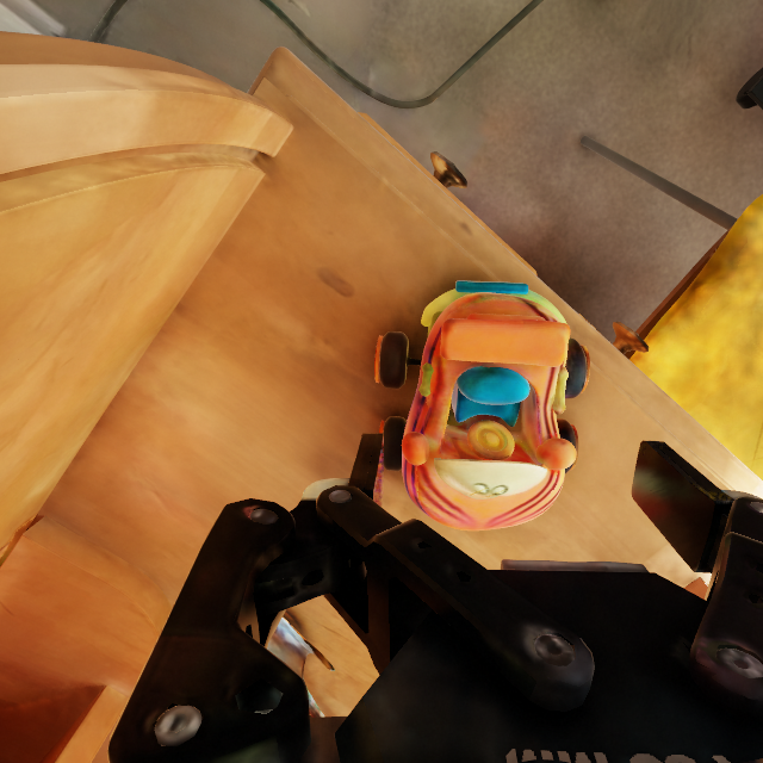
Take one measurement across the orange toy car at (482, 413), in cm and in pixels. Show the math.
Actual size ≈ 11.5 cm
Endpoints: (482, 281), (482, 530)
Size in the image = 530 − 281 = 249 px
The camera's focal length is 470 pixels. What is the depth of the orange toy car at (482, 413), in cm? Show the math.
Distance from the camera = focal length × actual size ÷ size in the image = 470 × 11.5 ÷ 249 = 21.7 cm
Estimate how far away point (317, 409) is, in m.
0.259
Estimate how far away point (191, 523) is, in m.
0.285
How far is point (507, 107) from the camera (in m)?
0.850
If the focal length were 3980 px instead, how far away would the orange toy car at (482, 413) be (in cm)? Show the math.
Distance from the camera = focal length × actual size ÷ size in the image = 3980 × 11.5 ÷ 249 = 183.8 cm
